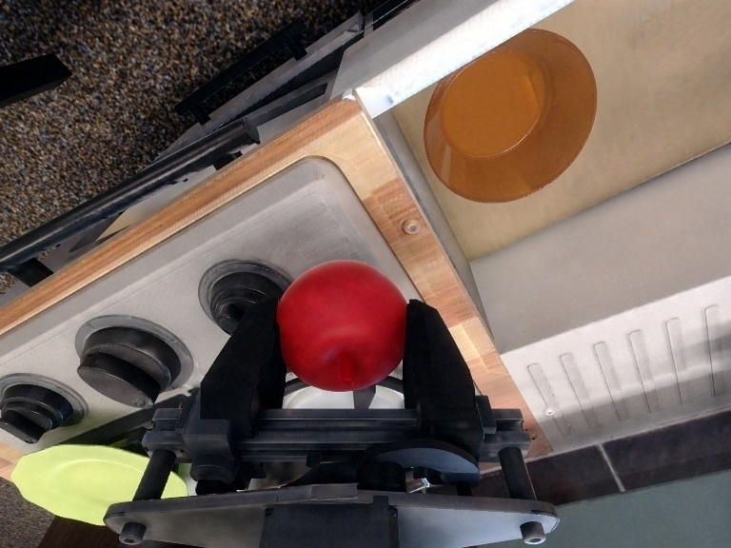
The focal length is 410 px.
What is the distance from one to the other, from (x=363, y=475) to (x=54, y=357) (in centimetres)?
21.0

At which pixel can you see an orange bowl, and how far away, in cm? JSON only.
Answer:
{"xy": [523, 92], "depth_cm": 23.3}

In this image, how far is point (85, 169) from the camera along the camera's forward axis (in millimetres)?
732

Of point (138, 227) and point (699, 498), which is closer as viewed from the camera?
point (138, 227)

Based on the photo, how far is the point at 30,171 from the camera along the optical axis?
735 mm

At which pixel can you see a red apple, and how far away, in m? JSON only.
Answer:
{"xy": [322, 320], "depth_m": 0.119}

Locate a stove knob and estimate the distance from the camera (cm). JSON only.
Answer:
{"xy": [145, 357], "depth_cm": 20.2}

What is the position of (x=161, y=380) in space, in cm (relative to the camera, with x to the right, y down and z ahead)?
(-10.5, 5.5, 21.3)

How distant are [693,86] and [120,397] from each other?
0.353 meters

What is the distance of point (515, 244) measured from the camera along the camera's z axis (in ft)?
0.970

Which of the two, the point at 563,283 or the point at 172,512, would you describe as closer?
the point at 172,512

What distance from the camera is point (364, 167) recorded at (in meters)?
0.168

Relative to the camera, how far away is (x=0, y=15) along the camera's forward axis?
593 millimetres

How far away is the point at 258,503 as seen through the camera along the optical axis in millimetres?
86

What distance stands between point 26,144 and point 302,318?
844 mm

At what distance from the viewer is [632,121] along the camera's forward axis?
0.811ft

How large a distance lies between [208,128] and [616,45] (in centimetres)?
43.9

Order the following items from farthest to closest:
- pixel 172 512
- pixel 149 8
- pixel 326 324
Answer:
pixel 149 8 → pixel 326 324 → pixel 172 512

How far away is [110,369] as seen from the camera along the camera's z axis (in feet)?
0.644

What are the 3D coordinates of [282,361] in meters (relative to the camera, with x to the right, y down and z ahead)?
(-0.026, 0.028, 0.131)
